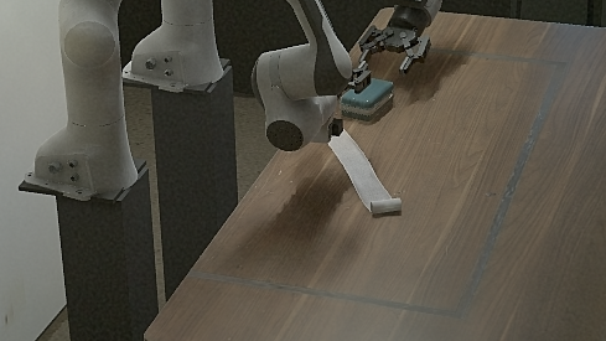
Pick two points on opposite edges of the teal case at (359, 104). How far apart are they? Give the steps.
Physical size ≈ 13.0 cm
Edges: (340, 114), (394, 88)
Size in pixels = √((394 - 340)² + (114 - 88)²) = 60 px
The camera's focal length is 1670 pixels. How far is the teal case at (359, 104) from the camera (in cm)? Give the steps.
Distance = focal length · physical size / size in pixels = 1670 · 13.0 / 60 = 361.8 cm
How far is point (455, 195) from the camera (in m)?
3.134
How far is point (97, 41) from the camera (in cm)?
302.2
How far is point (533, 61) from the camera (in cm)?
363.7
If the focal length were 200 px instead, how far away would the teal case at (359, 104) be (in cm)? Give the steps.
Distance = focal length · physical size / size in pixels = 200 · 13.0 / 60 = 43.3 cm
